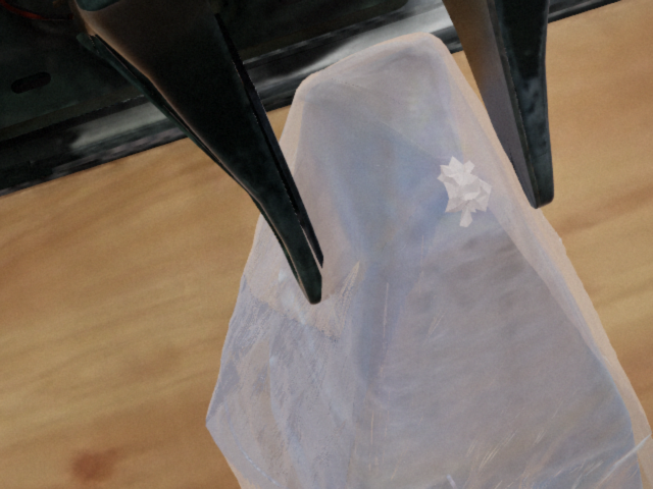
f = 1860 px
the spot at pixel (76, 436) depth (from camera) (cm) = 69
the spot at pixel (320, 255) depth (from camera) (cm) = 40
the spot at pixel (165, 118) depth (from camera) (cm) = 74
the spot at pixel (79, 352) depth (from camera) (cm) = 70
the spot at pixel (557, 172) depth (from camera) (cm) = 72
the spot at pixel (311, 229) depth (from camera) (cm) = 39
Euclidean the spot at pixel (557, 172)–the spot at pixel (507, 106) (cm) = 33
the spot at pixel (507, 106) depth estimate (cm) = 40
